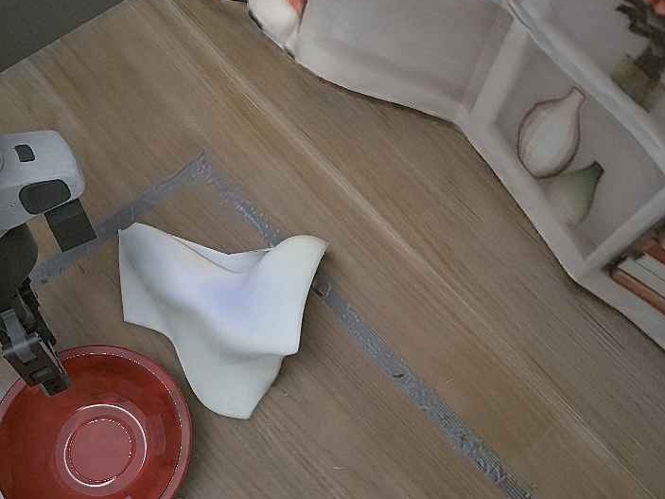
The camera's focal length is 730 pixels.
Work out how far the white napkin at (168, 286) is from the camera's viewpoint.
Estimated at 25.0 inches.
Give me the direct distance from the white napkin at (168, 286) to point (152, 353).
approx 3.6 inches
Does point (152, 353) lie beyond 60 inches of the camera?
no
